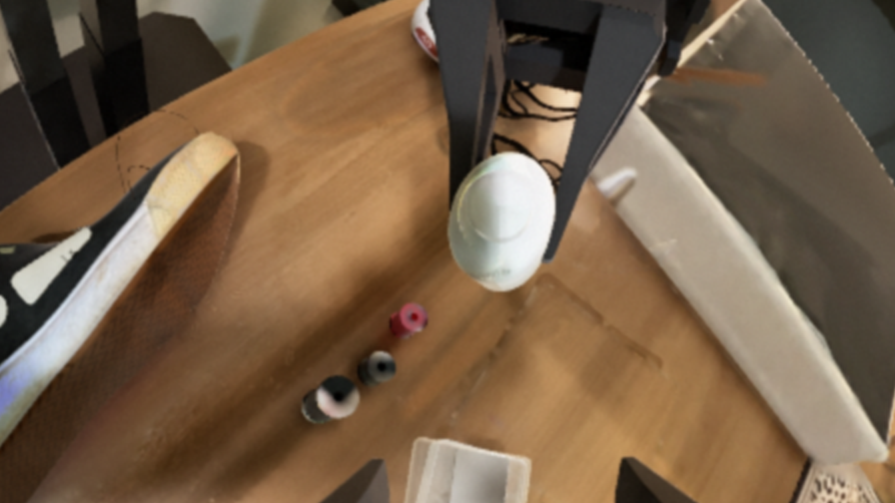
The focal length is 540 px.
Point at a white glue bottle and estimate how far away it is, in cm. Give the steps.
Position in the image: (500, 194)
Opposite edges: (480, 283), (523, 154)
Size in the image = √((523 - 480)² + (283 - 154)²) = 136 px
True size ≈ 3.5 cm
Depth = focal length · true size / size in the image = 540 · 3.5 / 136 = 13.9 cm
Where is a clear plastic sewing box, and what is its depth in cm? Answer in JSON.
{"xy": [484, 496], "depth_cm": 29.1}
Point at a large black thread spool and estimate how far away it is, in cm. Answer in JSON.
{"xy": [328, 394], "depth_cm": 24.2}
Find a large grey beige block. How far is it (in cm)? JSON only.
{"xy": [748, 218], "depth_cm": 39.8}
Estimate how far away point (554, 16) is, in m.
0.16
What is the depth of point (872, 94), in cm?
104.4
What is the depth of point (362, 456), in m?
0.29
